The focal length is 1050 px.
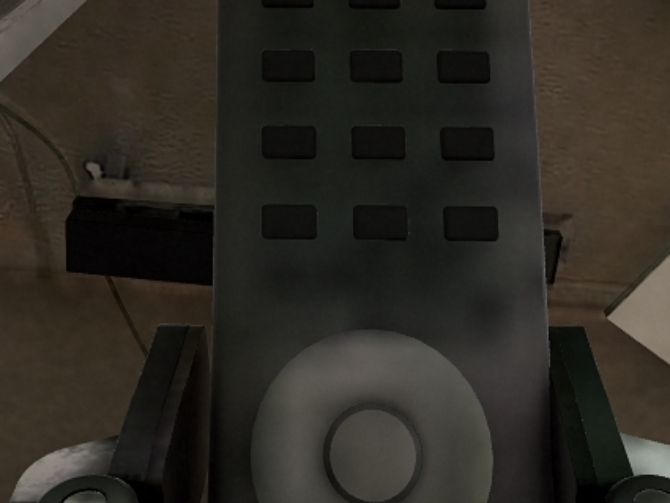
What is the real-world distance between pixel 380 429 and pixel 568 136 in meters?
1.273

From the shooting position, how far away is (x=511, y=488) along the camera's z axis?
14.2 centimetres

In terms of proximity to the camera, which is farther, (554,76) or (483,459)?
(554,76)

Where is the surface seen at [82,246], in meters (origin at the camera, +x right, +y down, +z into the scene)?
(-0.310, -0.006, 1.297)

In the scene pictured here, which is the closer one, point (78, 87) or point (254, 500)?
point (254, 500)

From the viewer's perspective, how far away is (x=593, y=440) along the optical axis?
0.438ft

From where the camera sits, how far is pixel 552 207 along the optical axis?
1.413 metres

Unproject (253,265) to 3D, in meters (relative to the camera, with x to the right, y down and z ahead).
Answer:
(-0.012, 0.002, 0.151)

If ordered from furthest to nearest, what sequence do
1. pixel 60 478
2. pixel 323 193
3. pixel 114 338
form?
pixel 114 338, pixel 323 193, pixel 60 478

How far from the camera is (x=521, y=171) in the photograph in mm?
153

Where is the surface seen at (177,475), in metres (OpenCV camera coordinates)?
(-0.021, 0.030, 0.139)

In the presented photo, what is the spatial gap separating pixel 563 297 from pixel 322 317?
1.365 meters

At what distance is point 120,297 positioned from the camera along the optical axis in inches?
58.86

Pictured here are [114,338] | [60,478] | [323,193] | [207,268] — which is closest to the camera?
[60,478]

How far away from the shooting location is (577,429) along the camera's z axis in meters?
0.136

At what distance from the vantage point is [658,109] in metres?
1.347

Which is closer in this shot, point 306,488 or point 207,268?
point 306,488

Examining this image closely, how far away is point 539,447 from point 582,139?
1.273 metres

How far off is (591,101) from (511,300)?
1252 mm

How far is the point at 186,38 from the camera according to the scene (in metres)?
1.326

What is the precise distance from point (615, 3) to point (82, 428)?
98.0cm

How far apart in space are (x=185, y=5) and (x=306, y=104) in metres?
1.199

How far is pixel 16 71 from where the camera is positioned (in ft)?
4.438
